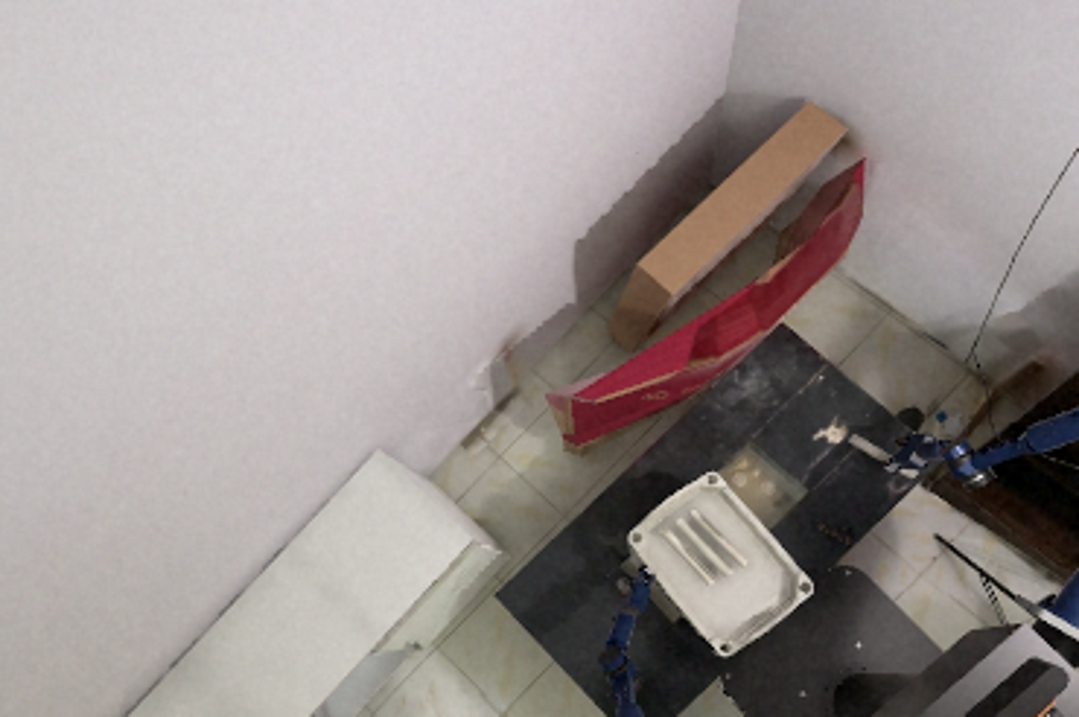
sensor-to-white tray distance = 216 centimetres.
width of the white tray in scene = 39 centimetres.
